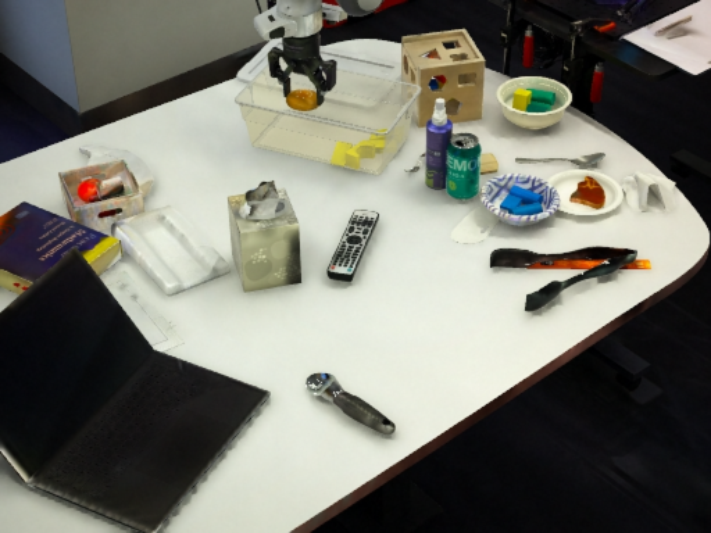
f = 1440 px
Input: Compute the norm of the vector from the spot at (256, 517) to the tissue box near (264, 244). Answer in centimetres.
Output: about 55cm
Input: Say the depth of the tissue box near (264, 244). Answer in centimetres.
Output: about 250cm
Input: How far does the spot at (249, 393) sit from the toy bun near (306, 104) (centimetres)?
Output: about 78cm
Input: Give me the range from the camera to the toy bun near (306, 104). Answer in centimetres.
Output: about 289cm
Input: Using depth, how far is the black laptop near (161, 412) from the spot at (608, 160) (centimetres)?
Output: about 110cm
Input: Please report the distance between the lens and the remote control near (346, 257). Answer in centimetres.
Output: about 259cm
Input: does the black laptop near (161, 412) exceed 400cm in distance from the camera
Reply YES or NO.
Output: NO
